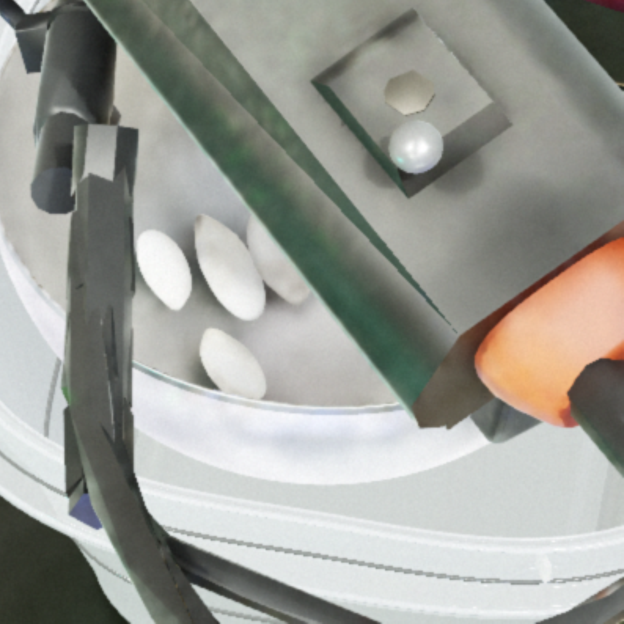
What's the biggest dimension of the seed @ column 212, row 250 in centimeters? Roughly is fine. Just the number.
2
